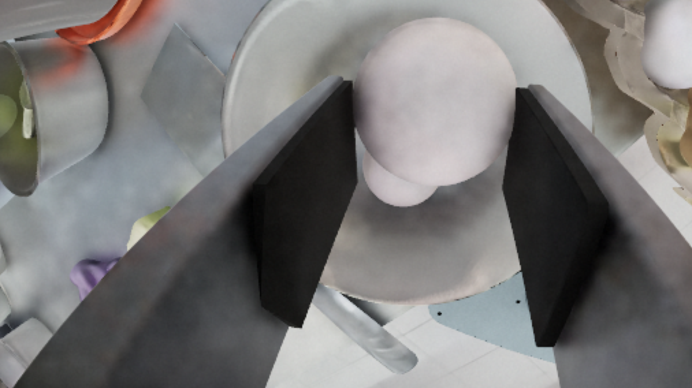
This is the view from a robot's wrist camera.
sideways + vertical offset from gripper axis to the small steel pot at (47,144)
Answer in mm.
left 269 and down 32
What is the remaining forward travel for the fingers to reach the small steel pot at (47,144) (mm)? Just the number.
61
